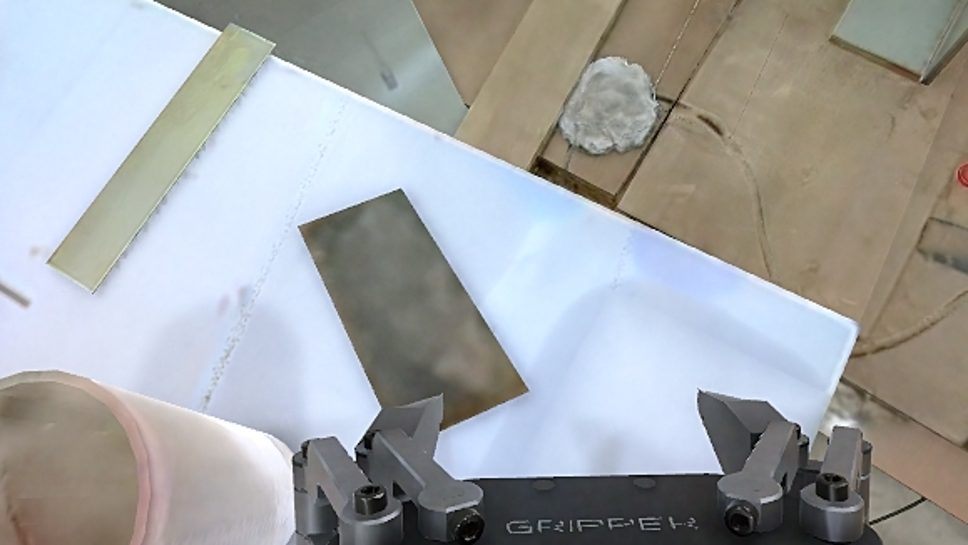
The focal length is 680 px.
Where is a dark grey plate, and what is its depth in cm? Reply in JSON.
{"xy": [405, 363], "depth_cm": 29.5}
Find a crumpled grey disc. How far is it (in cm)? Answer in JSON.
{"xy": [626, 97], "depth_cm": 112.8}
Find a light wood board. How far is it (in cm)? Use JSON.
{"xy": [582, 4], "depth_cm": 121.8}
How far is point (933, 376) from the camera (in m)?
1.008
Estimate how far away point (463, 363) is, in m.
0.292
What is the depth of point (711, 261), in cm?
29.7
